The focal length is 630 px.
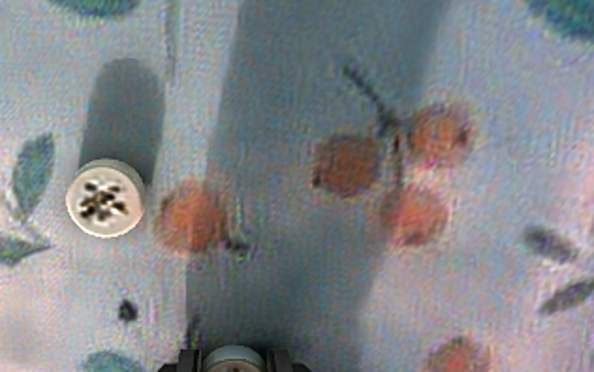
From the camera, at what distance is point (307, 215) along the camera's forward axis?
0.211 metres

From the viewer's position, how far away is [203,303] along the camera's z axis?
0.697 ft

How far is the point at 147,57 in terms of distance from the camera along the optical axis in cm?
19.5

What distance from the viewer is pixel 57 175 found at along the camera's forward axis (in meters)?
0.199

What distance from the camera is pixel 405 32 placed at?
0.665ft

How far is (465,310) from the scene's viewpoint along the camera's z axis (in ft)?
0.734

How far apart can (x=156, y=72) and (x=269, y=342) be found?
99 millimetres

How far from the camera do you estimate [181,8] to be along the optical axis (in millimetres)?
193

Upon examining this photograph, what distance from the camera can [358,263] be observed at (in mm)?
217

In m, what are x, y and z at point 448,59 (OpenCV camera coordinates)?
(0.046, -0.039, 0.206)

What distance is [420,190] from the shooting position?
0.214m

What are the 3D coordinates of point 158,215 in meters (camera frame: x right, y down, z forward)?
(-0.046, 0.010, 0.205)

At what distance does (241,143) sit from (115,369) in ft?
0.300

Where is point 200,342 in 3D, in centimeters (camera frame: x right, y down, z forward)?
(-3.4, 5.5, 21.5)
